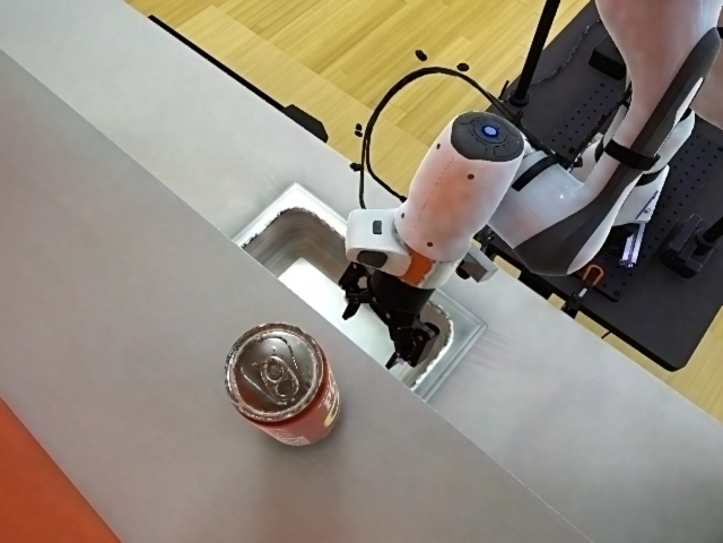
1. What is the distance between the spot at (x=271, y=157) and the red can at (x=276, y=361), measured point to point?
0.89 m.
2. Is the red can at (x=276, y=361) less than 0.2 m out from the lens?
Nope.
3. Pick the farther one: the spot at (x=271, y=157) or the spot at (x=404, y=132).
The spot at (x=404, y=132).
